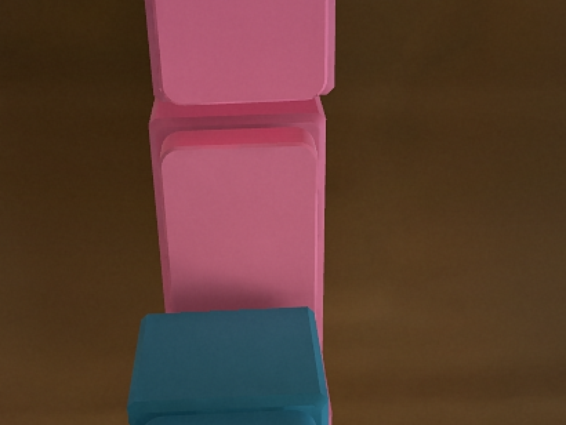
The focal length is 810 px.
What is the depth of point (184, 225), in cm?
9.1
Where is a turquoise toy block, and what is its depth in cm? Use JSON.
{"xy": [250, 402], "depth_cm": 8.0}
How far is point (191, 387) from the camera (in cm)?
8.2
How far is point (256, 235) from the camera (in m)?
0.092
